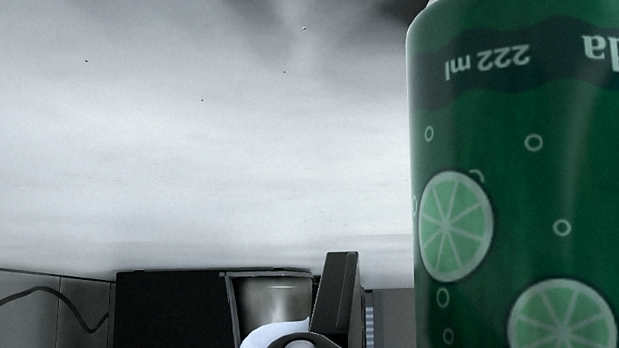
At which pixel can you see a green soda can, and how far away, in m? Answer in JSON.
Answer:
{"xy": [519, 221], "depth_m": 0.133}

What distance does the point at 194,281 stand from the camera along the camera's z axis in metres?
1.063

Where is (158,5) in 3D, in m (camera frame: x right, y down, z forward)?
(-0.035, -0.040, 0.174)

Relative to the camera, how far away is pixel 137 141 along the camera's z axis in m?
0.307

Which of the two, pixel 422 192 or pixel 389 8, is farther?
pixel 389 8

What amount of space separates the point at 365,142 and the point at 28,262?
71.6 cm

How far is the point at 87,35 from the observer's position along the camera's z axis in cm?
19.3

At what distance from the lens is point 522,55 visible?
13.8 cm

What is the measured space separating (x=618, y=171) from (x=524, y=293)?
29 mm

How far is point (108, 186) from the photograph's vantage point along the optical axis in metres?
0.411

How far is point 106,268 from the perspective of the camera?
3.430ft

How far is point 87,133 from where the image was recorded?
0.965 ft

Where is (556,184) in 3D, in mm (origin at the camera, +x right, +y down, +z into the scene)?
(46, 2, 132)

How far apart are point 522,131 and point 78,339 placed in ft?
3.939

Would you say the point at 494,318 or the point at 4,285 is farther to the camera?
the point at 4,285

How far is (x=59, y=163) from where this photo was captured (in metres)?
0.350

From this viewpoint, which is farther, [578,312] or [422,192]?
[422,192]

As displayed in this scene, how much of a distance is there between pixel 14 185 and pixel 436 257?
0.316 metres
